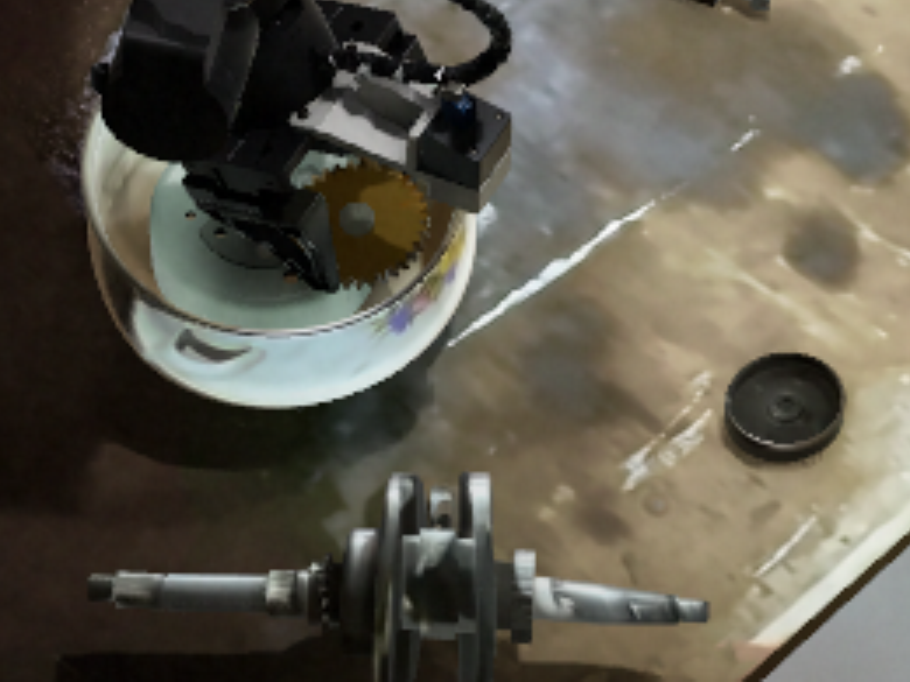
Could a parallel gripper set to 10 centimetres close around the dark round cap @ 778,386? yes
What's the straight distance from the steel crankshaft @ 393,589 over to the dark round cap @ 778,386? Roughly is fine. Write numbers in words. twenty-four centimetres
